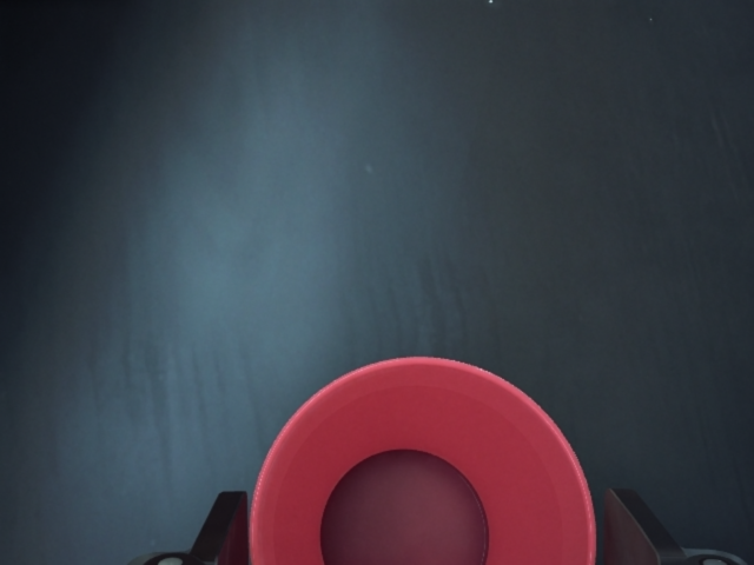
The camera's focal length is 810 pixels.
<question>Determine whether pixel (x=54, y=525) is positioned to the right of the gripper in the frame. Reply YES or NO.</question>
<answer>NO</answer>
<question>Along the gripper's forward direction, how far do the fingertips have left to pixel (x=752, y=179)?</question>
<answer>approx. 10.5 cm</answer>
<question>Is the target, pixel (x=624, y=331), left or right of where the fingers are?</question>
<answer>right</answer>
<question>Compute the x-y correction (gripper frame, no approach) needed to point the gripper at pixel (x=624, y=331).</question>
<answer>7.4 cm right / 3.1 cm up</answer>
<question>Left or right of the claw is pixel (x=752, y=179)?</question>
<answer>right</answer>
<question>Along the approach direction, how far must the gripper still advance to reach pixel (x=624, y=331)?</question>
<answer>approx. 7.8 cm</answer>
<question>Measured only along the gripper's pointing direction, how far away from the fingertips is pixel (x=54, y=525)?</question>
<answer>approx. 4.6 cm</answer>
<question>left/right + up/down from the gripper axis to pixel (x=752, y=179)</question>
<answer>12.7 cm right / 8.3 cm up</answer>
